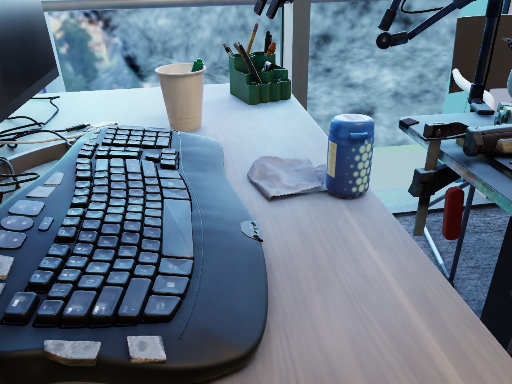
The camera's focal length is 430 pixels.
Find the distance between the blue gum bottle @ [343, 167] and the paper cup @ [180, 100]. Measure in cm.
34.9 cm
Verify: width of the blue gum bottle > 8 cm? True or false?
False
Who is nearer to the camera, the cloth or the dark pen @ [245, 55]?
The cloth
From the camera, how far is the cables @ [31, 125] in cm?
80.4 cm
Which one is farther, camera-wise: the paper cup or the blue gum bottle?
The paper cup
